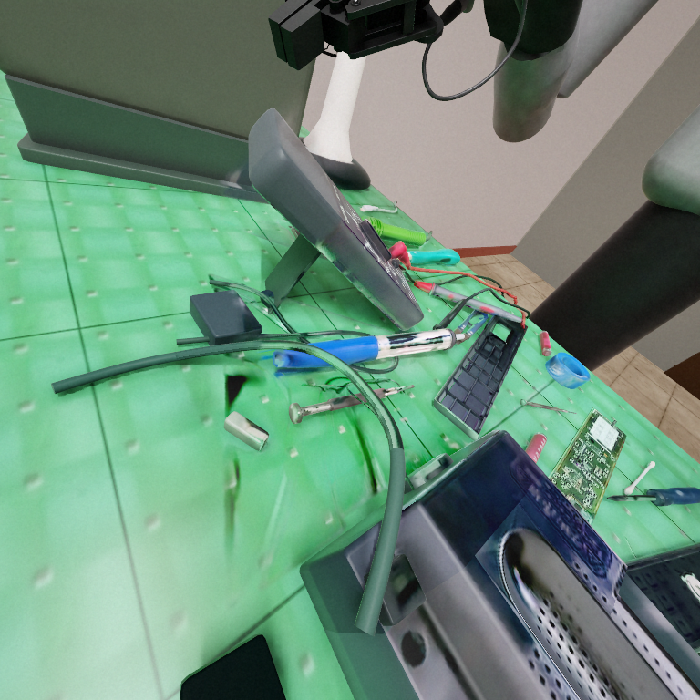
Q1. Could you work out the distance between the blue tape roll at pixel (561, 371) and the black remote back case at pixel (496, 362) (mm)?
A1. I get 79 mm.

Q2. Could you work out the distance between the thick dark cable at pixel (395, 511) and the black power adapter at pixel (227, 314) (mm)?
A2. I get 168 mm.

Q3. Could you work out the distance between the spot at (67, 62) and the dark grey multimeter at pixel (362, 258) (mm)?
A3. I get 289 mm.

